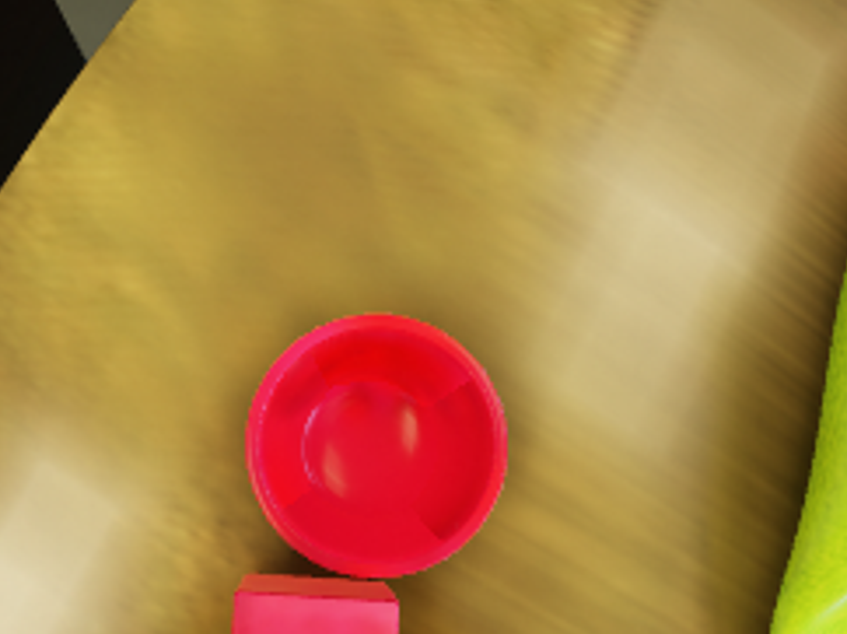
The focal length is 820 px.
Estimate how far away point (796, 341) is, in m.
0.175
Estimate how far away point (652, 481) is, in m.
0.172
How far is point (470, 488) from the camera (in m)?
0.154
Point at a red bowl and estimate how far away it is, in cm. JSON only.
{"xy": [351, 443], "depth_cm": 16.9}
